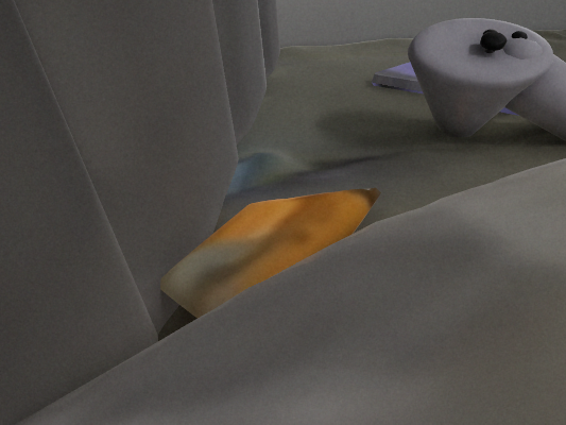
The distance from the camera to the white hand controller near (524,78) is 0.207 m.
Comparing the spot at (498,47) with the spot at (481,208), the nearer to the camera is the spot at (481,208).
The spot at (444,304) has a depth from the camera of 0.066 m.
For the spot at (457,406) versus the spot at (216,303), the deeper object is the spot at (216,303).
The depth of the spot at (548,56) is 0.215 m.
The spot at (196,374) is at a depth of 0.061 m.
